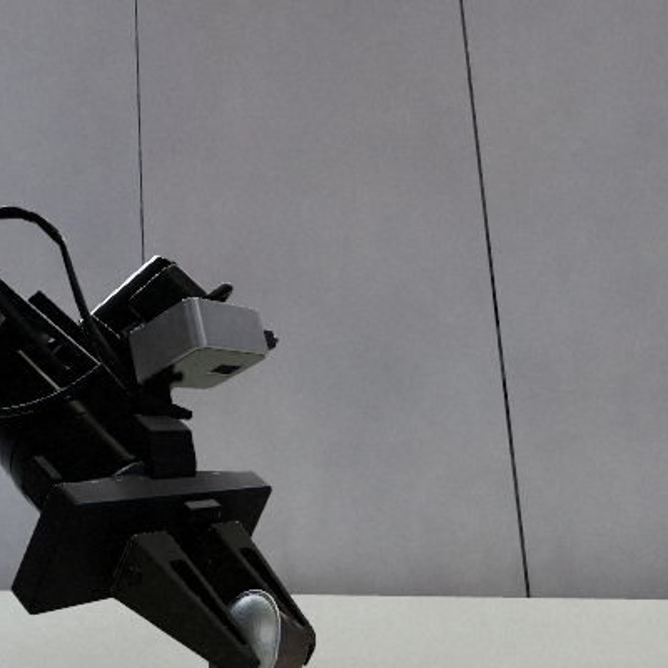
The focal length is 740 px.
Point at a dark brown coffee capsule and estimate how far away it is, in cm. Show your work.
Position in the image: (251, 613)
Endpoints: (248, 642), (292, 619)
Apparent size = sqrt((292 - 248)^2 + (642 - 619)^2) = 50 px
True size: about 1.9 cm
Distance from the camera = focal length * true size / apparent size = 740 * 1.9 / 50 = 28.1 cm
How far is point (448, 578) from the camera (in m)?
0.57
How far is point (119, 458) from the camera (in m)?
0.32
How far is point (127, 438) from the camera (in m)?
0.32
